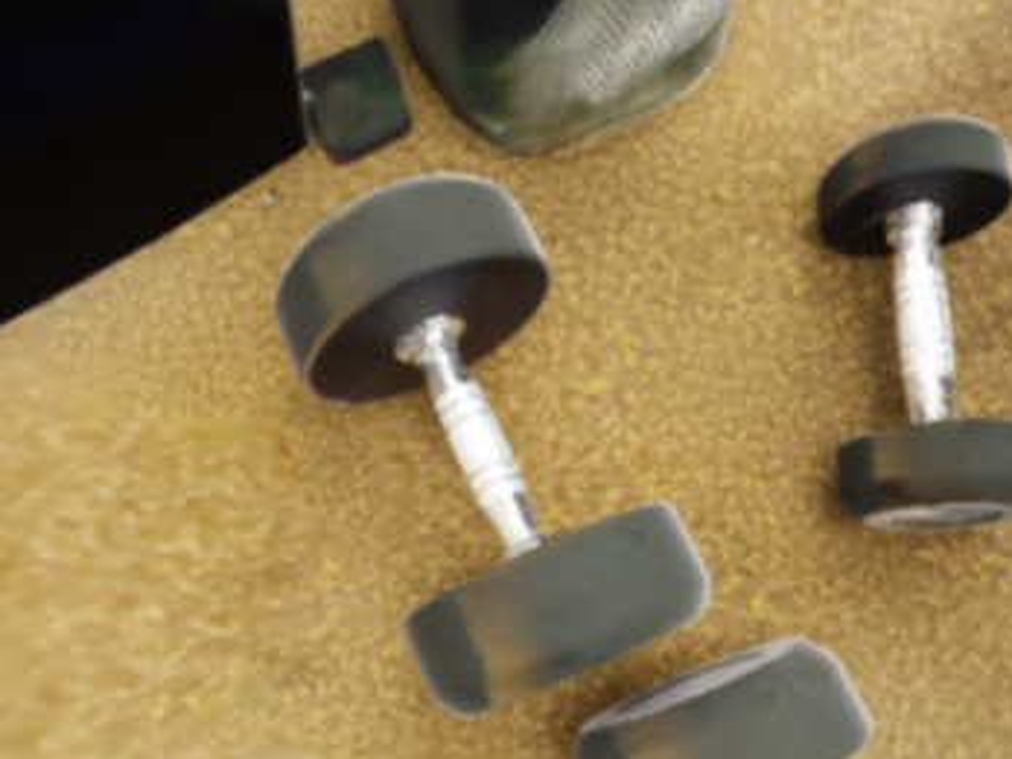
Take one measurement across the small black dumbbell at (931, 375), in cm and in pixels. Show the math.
True size ~ 24.9 cm
Opposite edges: (900, 122), (951, 530)
Size in pixels = sqrt((951 - 900)**2 + (530 - 122)**2) = 411 px
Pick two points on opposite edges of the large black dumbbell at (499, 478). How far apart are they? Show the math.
True size ~ 26.8 cm
Opposite edges: (373, 193), (585, 671)
Size in pixels = sqrt((585 - 373)**2 + (671 - 193)**2) = 523 px
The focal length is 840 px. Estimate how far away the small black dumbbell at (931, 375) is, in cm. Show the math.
Distance = focal length * true size / size in pixels = 840 * 24.9 / 411 = 50.9 cm
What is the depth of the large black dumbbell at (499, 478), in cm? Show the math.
Distance = focal length * true size / size in pixels = 840 * 26.8 / 523 = 43.0 cm
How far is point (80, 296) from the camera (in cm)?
62.8
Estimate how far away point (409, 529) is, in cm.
57.1
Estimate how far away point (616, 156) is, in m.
0.624
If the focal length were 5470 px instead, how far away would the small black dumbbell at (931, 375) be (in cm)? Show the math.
Distance = focal length * true size / size in pixels = 5470 * 24.9 / 411 = 331.4 cm
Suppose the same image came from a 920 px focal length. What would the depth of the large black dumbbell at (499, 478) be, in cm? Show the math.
Distance = focal length * true size / size in pixels = 920 * 26.8 / 523 = 47.1 cm
